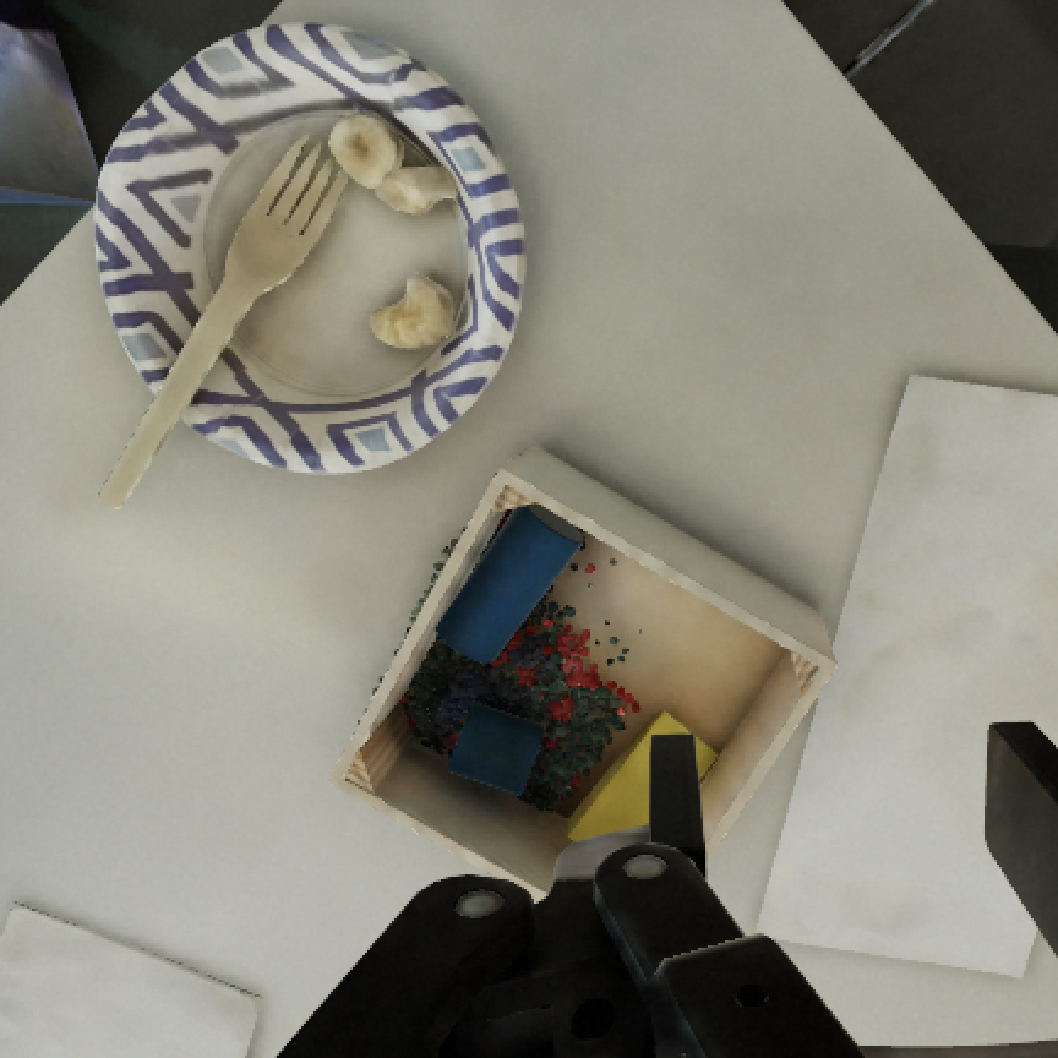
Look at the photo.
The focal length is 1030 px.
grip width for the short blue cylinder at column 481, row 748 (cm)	2.9
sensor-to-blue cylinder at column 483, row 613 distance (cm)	37.8
